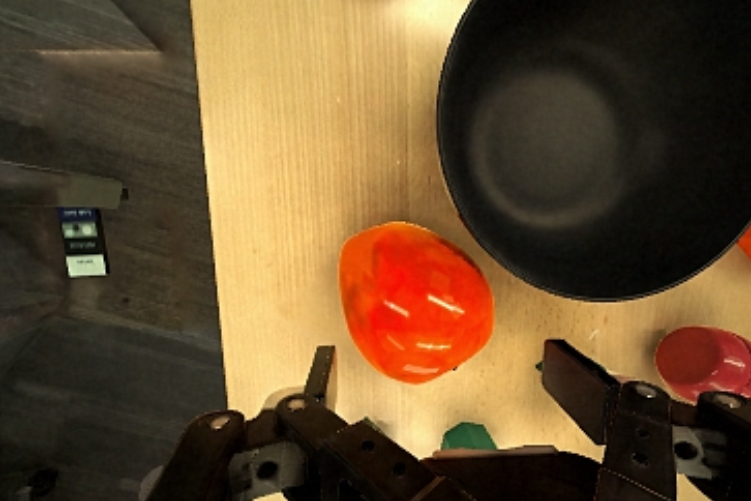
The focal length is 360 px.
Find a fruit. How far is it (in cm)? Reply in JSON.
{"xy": [431, 288], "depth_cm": 16.0}
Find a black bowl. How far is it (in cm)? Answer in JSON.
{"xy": [582, 63], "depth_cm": 21.5}
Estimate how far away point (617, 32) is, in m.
0.202
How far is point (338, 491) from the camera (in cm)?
7.6
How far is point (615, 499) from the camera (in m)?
0.063
